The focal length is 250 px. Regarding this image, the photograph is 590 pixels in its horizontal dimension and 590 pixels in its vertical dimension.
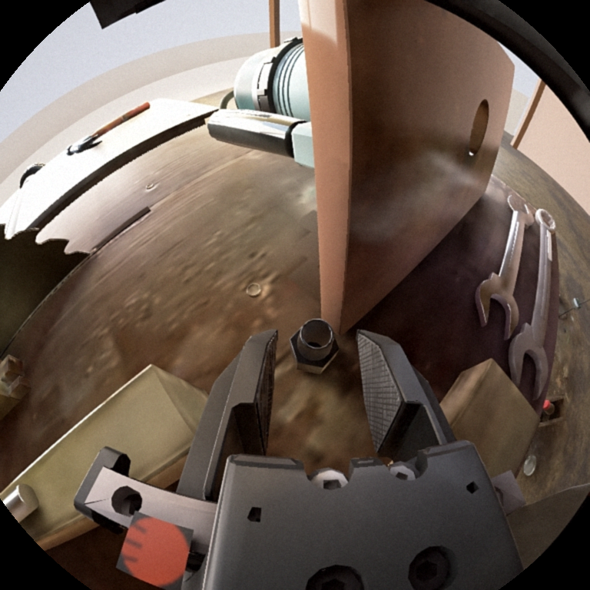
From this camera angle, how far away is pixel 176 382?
0.083 meters

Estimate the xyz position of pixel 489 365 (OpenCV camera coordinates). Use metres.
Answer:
(0.099, 0.036, 0.095)

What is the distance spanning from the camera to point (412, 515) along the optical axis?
0.66 inches

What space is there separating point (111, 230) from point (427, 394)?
26.3 cm

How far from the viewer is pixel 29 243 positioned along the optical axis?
11.1cm

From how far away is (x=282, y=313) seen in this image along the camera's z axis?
0.474 feet

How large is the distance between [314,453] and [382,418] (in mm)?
62

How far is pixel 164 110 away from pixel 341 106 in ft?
2.149

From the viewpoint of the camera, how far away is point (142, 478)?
5.1 cm

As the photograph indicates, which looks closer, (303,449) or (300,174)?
(303,449)

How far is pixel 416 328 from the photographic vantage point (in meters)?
0.139

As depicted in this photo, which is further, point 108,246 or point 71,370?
point 108,246

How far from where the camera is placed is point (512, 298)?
142mm

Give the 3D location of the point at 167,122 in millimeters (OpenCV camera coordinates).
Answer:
(-260, -351, 369)

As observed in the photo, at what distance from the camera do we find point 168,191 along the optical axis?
208mm

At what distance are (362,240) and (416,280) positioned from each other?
95mm

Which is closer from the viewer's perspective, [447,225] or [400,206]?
[400,206]
